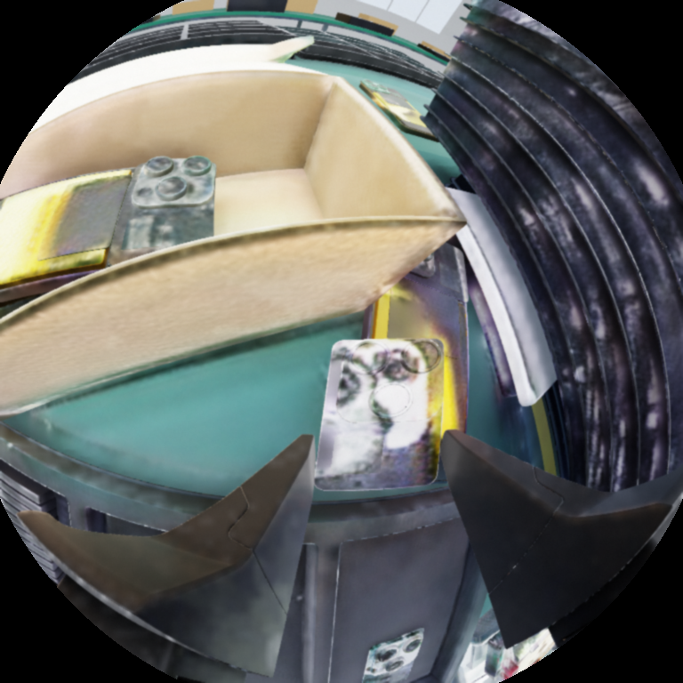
closer: the phone @ (404, 116) or pixel (78, 377) = Pixel (78, 377).
farther from viewpoint pixel (181, 550) vs pixel (68, 378) = Pixel (68, 378).
pixel (365, 571) camera depth = 9 cm.
camera-to-pixel (328, 420) distance = 9 cm.
camera depth of pixel (172, 219) = 9 cm.
camera-to-pixel (344, 547) distance = 10 cm.
real distance pixel (78, 377) to the phone @ (404, 116) = 39 cm.
3D distance between pixel (172, 219) and pixel (328, 420) = 10 cm.
